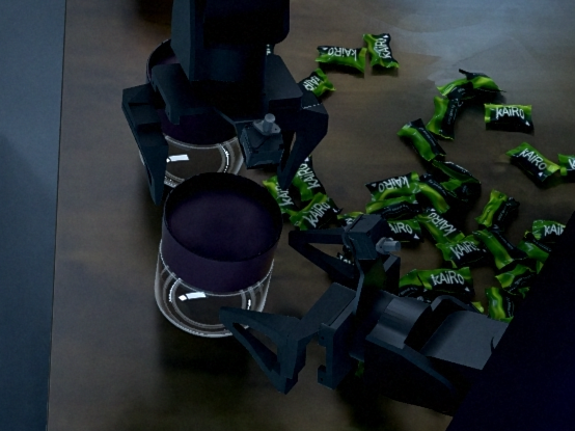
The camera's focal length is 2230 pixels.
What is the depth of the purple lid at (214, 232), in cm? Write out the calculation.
True size ≈ 9.2 cm
Opposite edges: (161, 232), (281, 232)
Size in pixels = 281 - 161 = 120 px
Depth = focal length × true size / size in pixels = 2230 × 9.2 / 120 = 171.0 cm
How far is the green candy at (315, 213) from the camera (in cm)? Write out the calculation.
True size ≈ 2.1 cm
Opposite edges: (308, 205), (324, 224)
Size in pixels = √((324 - 308)² + (224 - 205)²) = 25 px
Depth = focal length × true size / size in pixels = 2230 × 2.1 / 25 = 187.3 cm
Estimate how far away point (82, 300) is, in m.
1.788
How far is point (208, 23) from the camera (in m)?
1.610
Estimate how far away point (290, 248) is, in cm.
185.2
